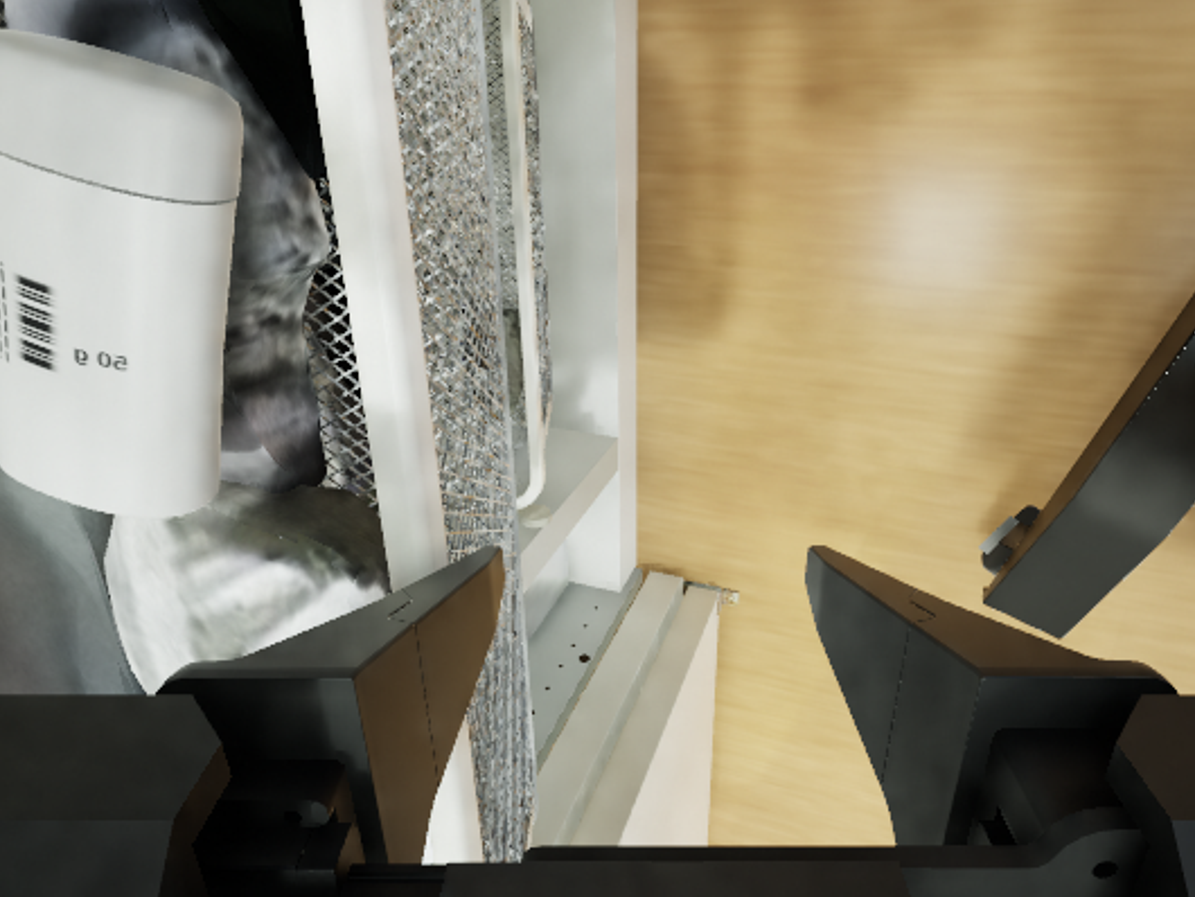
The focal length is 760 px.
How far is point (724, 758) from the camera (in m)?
0.993
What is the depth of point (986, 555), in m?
0.745
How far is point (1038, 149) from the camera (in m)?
0.621
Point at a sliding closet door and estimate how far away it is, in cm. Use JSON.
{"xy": [654, 787], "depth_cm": 68.9}
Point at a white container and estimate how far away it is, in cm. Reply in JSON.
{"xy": [120, 215], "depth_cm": 16.5}
